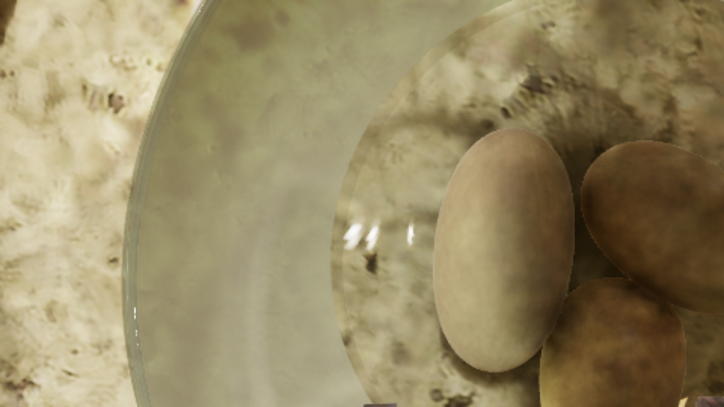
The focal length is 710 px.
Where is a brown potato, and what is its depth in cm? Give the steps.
Pixel: (622, 388)
Edges: (540, 382), (684, 382)
Apparent span = 684 - 540 = 144 px
Real span ≈ 5.0 cm
Depth = focal length · real span / apparent span = 710 · 5.0 / 144 = 24.7 cm
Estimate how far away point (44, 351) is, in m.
0.290
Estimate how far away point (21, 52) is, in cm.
26.8
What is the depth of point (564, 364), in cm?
25.0
